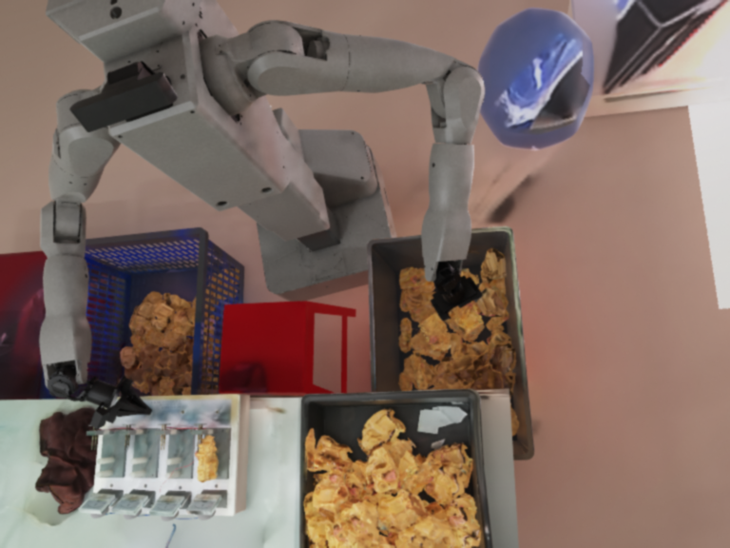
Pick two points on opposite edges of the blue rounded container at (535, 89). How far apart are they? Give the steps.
Real size ≈ 51.2 cm
Edge pixels: (535, 7), (535, 150)
Size in the image = 150 - 7 = 143 px
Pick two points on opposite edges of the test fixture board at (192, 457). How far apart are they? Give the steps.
Real size ≈ 40.0 cm
Edge pixels: (96, 457), (248, 457)
Size in the image = 248 - 96 = 152 px
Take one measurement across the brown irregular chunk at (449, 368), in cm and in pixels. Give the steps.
Real size ≈ 11.0 cm
Edge pixels: (435, 373), (473, 362)
Size in the image = sqrt((473 - 435)^2 + (373 - 362)^2) = 40 px
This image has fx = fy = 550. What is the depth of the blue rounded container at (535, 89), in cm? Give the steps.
Distance from the camera = focal length * real size / size in the image = 550 * 51.2 / 143 = 196.9 cm
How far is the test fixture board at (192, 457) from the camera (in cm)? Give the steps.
Distance from the camera = focal length * real size / size in the image = 550 * 40.0 / 152 = 144.7 cm
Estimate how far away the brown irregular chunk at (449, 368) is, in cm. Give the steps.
Distance from the camera = focal length * real size / size in the image = 550 * 11.0 / 40 = 151.2 cm
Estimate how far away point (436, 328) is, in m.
1.58
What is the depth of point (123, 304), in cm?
242.9
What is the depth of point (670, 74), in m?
1.97
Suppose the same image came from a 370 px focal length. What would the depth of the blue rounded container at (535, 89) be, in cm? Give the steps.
Distance from the camera = focal length * real size / size in the image = 370 * 51.2 / 143 = 132.5 cm
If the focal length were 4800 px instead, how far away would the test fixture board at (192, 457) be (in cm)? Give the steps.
Distance from the camera = focal length * real size / size in the image = 4800 * 40.0 / 152 = 1263.2 cm
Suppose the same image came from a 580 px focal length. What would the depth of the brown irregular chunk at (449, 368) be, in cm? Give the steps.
Distance from the camera = focal length * real size / size in the image = 580 * 11.0 / 40 = 159.5 cm
